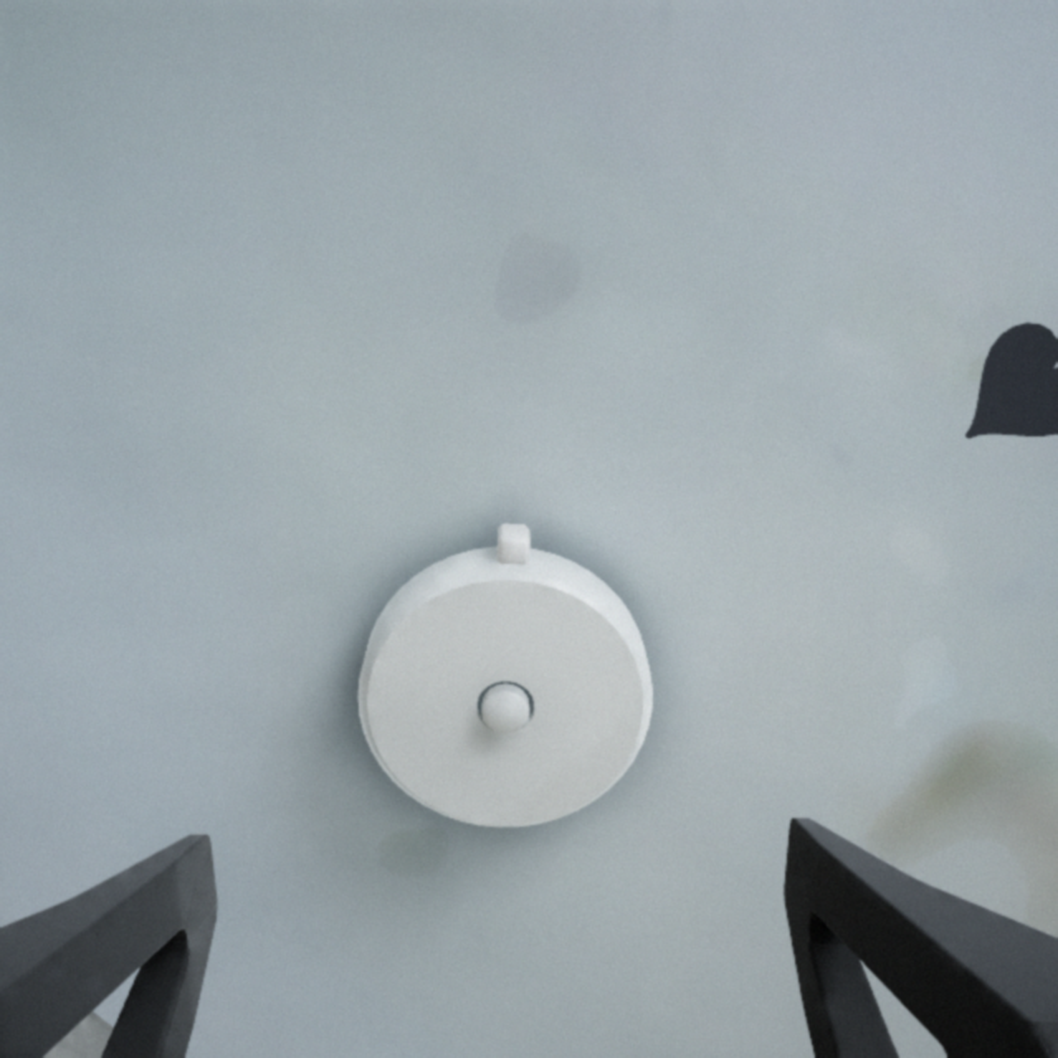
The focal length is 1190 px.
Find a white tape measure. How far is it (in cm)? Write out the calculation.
Pixel: (438, 668)
Edges: (403, 790), (608, 585)
Size in the image = √((608 - 403)² + (790 - 585)²) = 290 px
Real size ≈ 5.7 cm
Distance from the camera = focal length · real size / size in the image = 1190 · 5.7 / 290 = 23.4 cm
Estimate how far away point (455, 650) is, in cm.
22.4
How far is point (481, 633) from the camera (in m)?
0.22
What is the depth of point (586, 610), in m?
0.22
